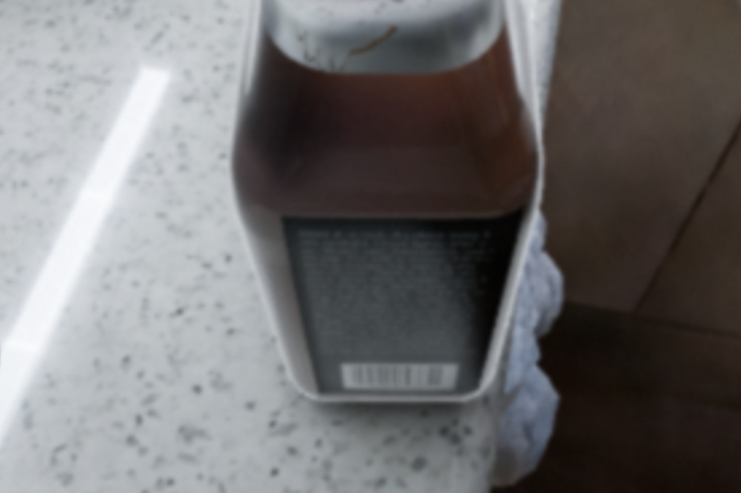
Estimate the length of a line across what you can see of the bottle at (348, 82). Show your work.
Real size ≈ 5.8 cm
Edges: (237, 82), (536, 82)
Size in pixels = 536 - 237 = 299 px
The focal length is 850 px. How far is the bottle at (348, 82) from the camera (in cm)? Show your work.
Depth = focal length * real size / size in pixels = 850 * 5.8 / 299 = 16.5 cm
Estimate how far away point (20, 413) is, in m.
0.258
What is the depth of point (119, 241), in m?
0.292
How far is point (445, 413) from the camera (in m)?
0.260
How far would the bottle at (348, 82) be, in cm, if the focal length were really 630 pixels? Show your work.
Depth = focal length * real size / size in pixels = 630 * 5.8 / 299 = 12.2 cm
